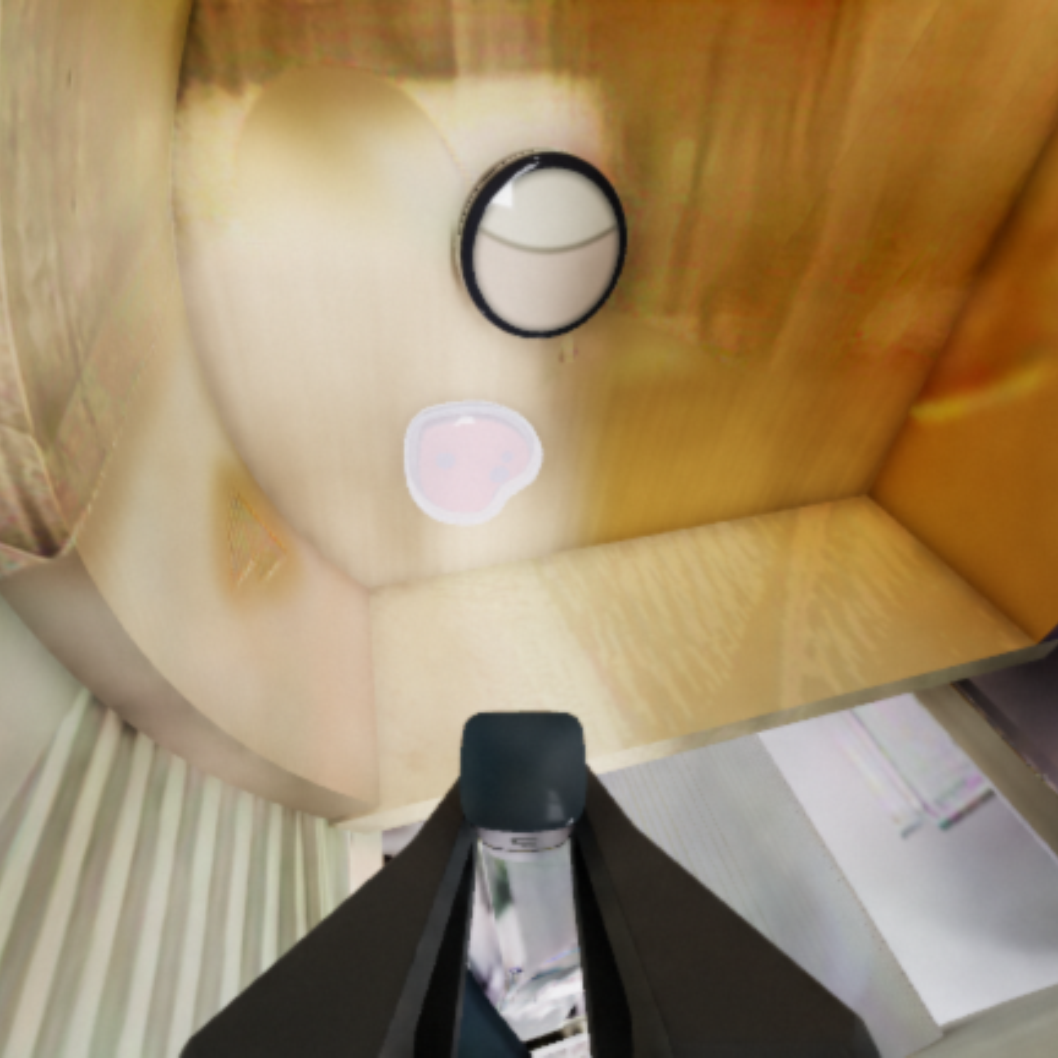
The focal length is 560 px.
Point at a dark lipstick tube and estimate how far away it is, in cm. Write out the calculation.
Position in the image: (522, 811)
Edge pixels: (460, 786), (587, 786)
Size in the image = 587 − 460 = 127 px
Actual size ≈ 2.1 cm
Distance from the camera = focal length × actual size / size in the image = 560 × 2.1 / 127 = 9.3 cm
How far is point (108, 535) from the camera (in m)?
0.109
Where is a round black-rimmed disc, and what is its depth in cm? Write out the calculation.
Position in the image: (515, 260)
Edge pixels: (455, 243), (626, 243)
Size in the image = 626 − 455 = 171 px
Actual size ≈ 5.2 cm
Distance from the camera = focal length × actual size / size in the image = 560 × 5.2 / 171 = 17.0 cm
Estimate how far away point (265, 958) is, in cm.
14.1
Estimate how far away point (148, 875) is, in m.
0.121
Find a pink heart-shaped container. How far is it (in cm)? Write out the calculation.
Position in the image: (481, 466)
Edge pixels: (404, 462), (541, 462)
Size in the image = 541 − 404 = 137 px
Actual size ≈ 5.3 cm
Distance from the camera = focal length × actual size / size in the image = 560 × 5.3 / 137 = 21.7 cm
